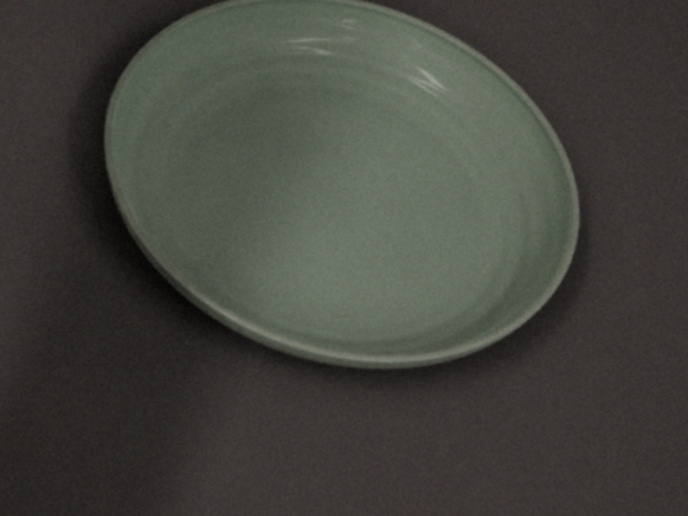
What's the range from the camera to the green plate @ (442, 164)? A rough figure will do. Close to 72 centimeters.
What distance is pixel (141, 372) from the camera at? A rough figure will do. I'd estimate 62 centimeters.
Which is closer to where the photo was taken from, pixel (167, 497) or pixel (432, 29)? Pixel (167, 497), by the look of it.
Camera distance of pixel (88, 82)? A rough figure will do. Approximately 71 centimeters.
